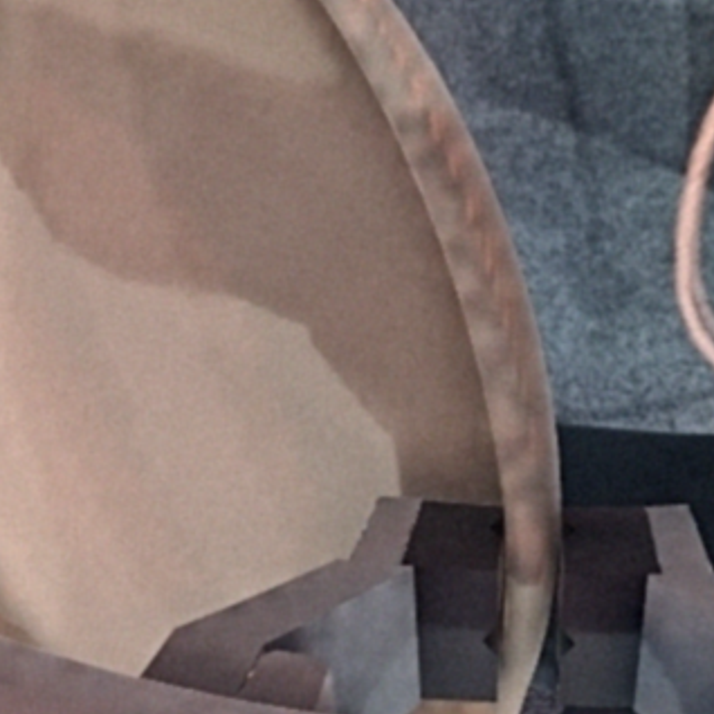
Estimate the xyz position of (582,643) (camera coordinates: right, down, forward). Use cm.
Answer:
(2.1, 3.0, 7.4)

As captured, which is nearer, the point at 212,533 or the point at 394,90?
the point at 394,90

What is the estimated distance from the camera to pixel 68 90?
125 millimetres

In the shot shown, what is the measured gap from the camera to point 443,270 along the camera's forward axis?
3.64 inches

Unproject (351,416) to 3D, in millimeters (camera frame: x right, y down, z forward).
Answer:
(-1, 8, 108)

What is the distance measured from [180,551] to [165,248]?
0.185 feet

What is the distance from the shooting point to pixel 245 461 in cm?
12.3

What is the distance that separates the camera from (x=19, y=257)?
0.15 meters

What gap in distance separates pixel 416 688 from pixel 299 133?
6.8 cm

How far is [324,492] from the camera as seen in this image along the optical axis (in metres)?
0.12

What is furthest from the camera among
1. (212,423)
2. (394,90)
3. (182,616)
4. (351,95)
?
(182,616)

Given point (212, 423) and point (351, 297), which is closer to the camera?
point (351, 297)

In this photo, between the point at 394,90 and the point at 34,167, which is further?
the point at 34,167

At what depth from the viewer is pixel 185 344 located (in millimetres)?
123

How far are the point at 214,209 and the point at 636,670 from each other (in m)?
0.08

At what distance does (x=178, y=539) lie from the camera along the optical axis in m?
0.14

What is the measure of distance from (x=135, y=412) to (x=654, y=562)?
0.09 metres

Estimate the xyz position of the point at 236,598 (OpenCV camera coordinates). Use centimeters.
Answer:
(-2.3, 4.3, 13.7)

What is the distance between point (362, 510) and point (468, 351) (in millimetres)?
32

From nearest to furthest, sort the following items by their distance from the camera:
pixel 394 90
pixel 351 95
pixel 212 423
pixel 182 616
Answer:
pixel 394 90
pixel 351 95
pixel 212 423
pixel 182 616

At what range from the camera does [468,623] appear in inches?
3.00

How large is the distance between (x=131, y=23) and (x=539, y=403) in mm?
84

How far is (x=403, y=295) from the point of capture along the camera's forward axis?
0.10 metres
